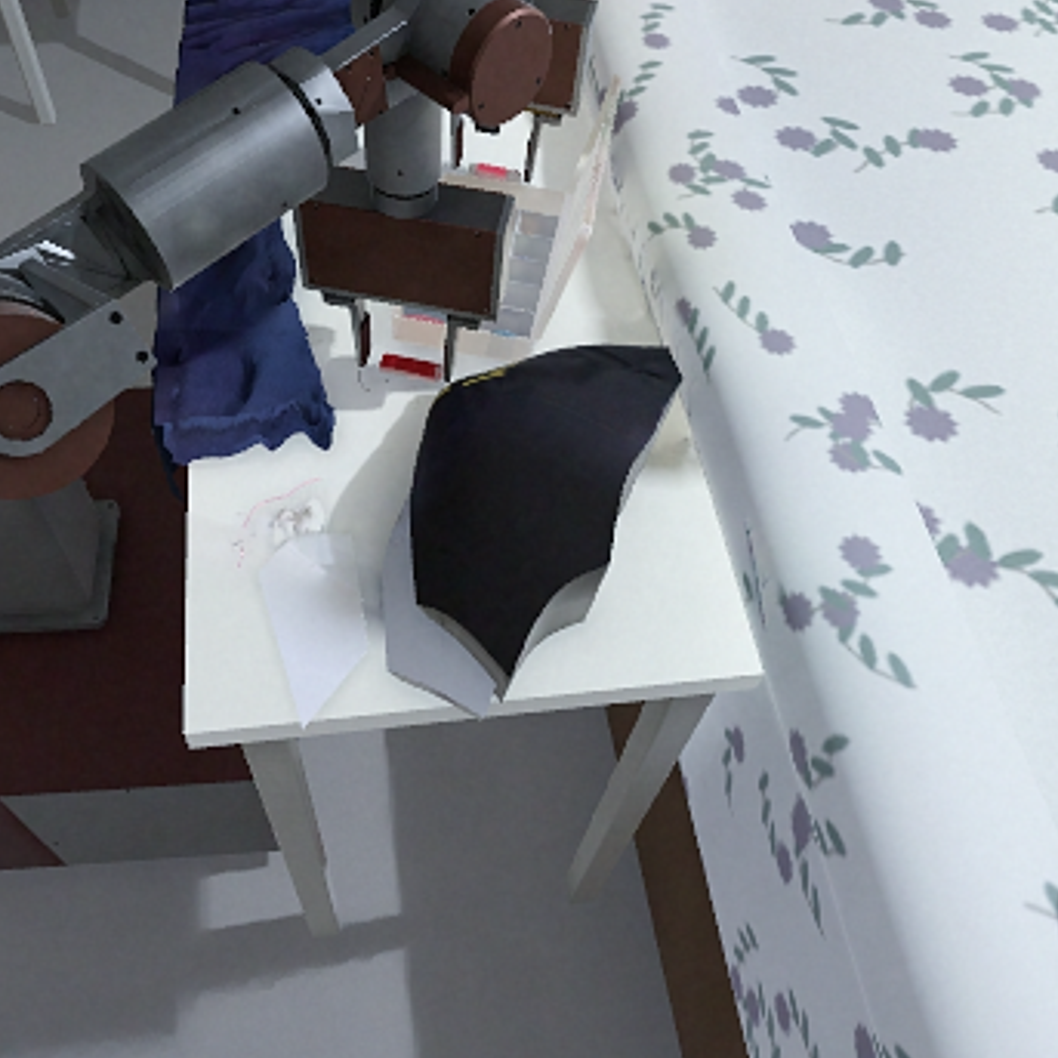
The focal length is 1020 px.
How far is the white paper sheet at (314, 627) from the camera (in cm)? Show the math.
Physical span ≈ 6.2 cm
Edges: (275, 634), (363, 620)
Apparent span = sqrt((363 - 275)^2 + (634 - 620)^2) = 89 px
Depth = focal length * physical span / apparent span = 1020 * 6.2 / 89 = 71.1 cm
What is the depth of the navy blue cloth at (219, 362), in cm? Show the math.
Physical span ≈ 13.3 cm
Edges: (151, 381), (308, 340)
Apparent span = sqrt((308 - 151)^2 + (381 - 340)^2) = 162 px
Depth = focal length * physical span / apparent span = 1020 * 13.3 / 162 = 83.7 cm
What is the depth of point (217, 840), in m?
1.261
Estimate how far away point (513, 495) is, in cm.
68.8
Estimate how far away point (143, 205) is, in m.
0.490
